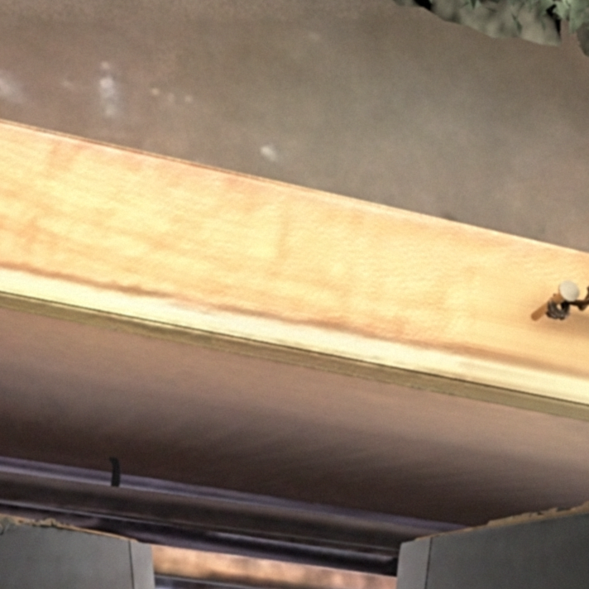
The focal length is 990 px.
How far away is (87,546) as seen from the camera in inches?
2.71

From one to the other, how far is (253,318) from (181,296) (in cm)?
2.0

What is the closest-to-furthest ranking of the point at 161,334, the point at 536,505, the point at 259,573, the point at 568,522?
the point at 568,522 < the point at 161,334 < the point at 259,573 < the point at 536,505

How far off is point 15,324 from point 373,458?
0.22 meters

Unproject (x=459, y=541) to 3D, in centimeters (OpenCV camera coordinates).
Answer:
(1.3, 1.9, 7.7)

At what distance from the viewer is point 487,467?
16.17 inches

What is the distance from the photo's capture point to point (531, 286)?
28.3 cm

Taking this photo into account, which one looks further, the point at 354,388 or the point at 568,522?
the point at 354,388

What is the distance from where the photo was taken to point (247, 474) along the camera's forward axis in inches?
23.26

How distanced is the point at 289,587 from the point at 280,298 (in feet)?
0.40

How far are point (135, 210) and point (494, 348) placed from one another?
0.10 m

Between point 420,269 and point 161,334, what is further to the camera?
point 420,269

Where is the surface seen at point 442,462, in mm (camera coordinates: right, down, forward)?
(62, 70, 413)

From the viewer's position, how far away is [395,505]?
675mm

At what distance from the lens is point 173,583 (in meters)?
0.36

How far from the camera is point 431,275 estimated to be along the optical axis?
275mm

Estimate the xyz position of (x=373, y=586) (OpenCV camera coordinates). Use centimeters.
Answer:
(2.7, 10.1, 33.8)

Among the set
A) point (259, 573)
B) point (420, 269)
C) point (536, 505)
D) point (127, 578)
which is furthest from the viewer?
point (536, 505)

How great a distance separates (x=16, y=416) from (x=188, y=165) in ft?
0.78

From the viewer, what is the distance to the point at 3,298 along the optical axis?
242mm

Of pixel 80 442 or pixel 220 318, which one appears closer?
pixel 220 318

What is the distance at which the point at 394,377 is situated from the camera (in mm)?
265

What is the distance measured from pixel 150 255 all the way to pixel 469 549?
0.19 meters
